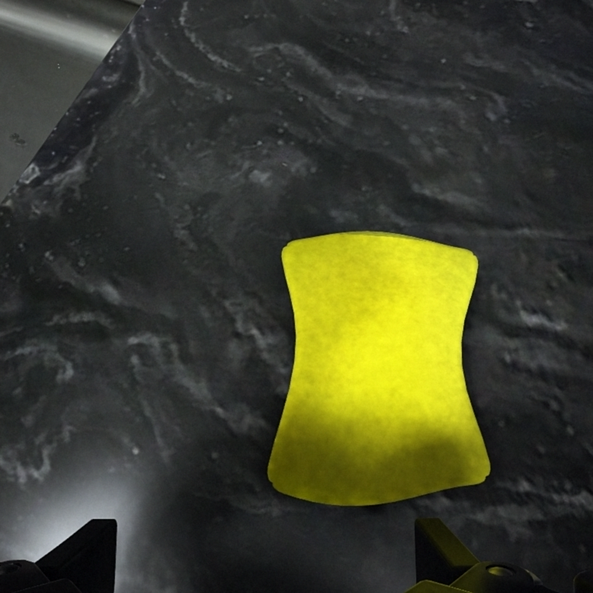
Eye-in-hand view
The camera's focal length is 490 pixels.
What's the range from the camera to the yellow sponge at (x=393, y=355)?
(A) 7.0 in (B) 4.2 in
A
depth of the spot at (x=293, y=9)
(A) 6.4 in (B) 10.8 in
B
how far away is the spot at (x=142, y=442) from the camera in this shot
(A) 4.1 in (B) 7.7 in
B
Who's closer to the camera, the spot at (x=519, y=30) or the spot at (x=455, y=343)?
(A) the spot at (x=455, y=343) (B) the spot at (x=519, y=30)
A
The spot at (x=243, y=221) closer than 5 in to the lens?
(A) No (B) Yes
A
What is the true 3D distance from the yellow sponge at (x=393, y=355) to the spot at (x=293, y=9)?
(A) 8.2 in (B) 1.9 in (C) 17.2 in (D) 3.9 in
A
What's the distance from my viewpoint to the spot at (x=267, y=358)?
(A) 8.2 in (B) 4.5 in
A
